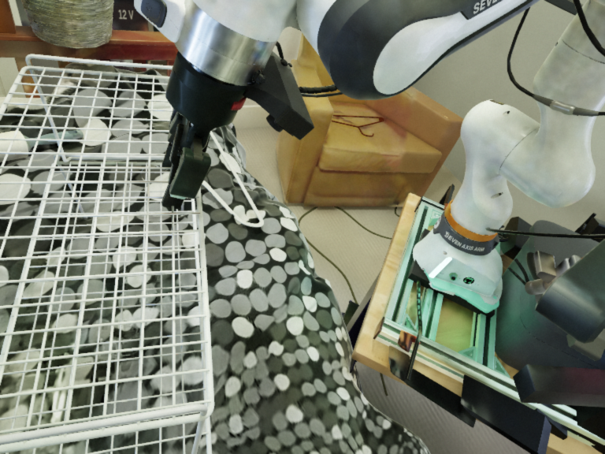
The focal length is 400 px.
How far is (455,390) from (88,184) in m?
0.91

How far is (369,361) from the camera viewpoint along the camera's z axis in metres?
0.82

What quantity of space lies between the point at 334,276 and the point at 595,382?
158.3cm

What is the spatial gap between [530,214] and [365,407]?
59.27 inches

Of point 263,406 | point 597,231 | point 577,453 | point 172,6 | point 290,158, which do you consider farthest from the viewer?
point 290,158

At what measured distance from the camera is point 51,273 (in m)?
0.76

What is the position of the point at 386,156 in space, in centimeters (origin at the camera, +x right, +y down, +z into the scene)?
(41.8, -35.1, 200.0)

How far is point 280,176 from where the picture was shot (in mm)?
2241

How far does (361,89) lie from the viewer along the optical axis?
33.9 centimetres

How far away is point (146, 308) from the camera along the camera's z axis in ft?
2.47

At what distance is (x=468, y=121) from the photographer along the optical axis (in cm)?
77.2

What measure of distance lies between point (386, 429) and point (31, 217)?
2.216 ft

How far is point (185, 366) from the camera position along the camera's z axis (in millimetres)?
686

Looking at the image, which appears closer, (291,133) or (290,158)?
(291,133)

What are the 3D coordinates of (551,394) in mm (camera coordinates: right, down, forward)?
(220, 148, 355)

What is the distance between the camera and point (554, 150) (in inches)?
25.94

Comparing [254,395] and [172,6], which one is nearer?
[172,6]
